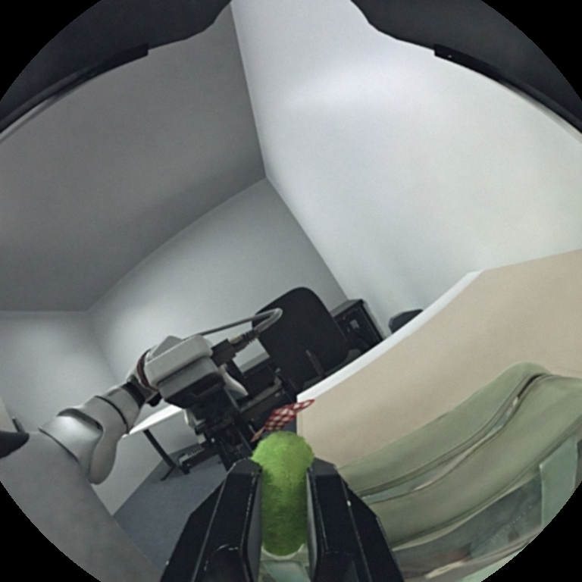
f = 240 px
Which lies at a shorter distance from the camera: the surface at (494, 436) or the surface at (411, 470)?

The surface at (494, 436) is nearer.

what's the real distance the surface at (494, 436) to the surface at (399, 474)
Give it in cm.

Estimated: 5.7 centimetres.

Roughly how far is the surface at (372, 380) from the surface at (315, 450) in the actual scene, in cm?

That's roughly 22.5 centimetres.

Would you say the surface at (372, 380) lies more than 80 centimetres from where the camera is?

No

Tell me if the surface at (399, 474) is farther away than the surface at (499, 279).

No

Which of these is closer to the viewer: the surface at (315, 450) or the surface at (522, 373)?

the surface at (522, 373)

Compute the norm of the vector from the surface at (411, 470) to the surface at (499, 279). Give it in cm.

About 67.4 centimetres.

